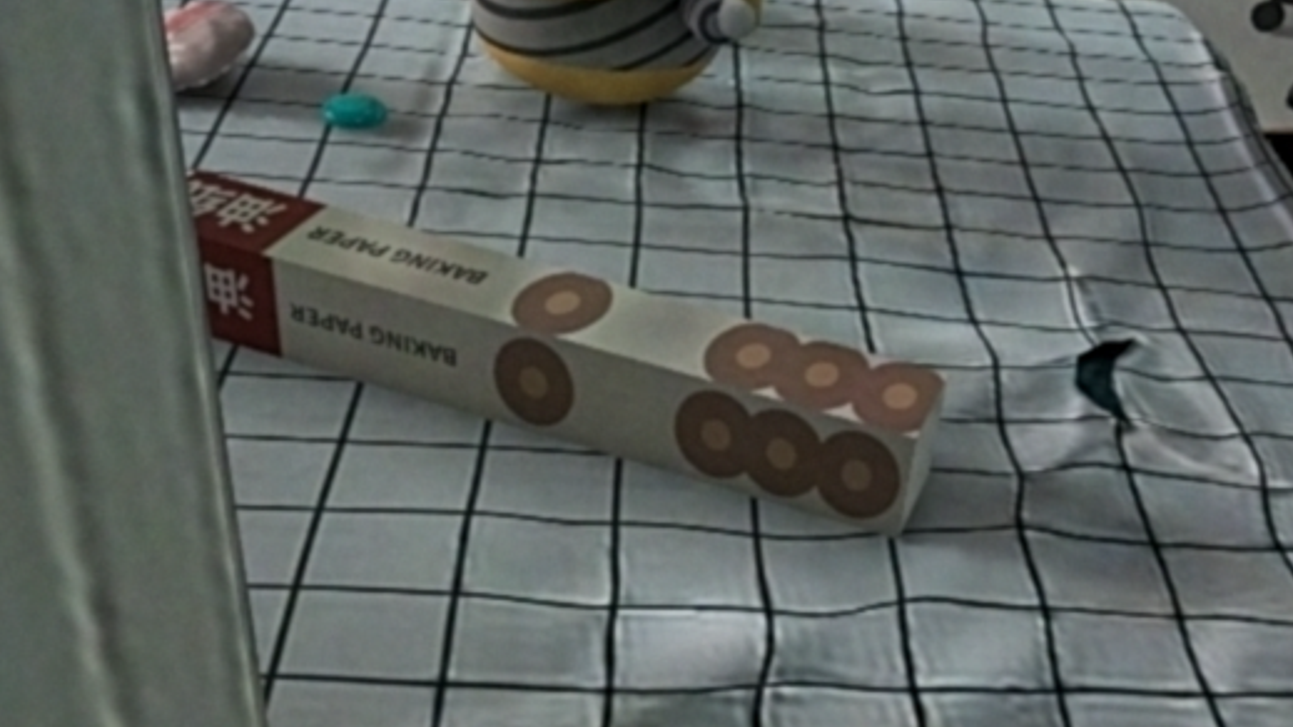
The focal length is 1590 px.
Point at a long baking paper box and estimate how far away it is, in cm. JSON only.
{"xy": [743, 397], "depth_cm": 52.1}
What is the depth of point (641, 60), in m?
0.74
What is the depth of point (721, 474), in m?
0.54
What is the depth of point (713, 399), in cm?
52.6
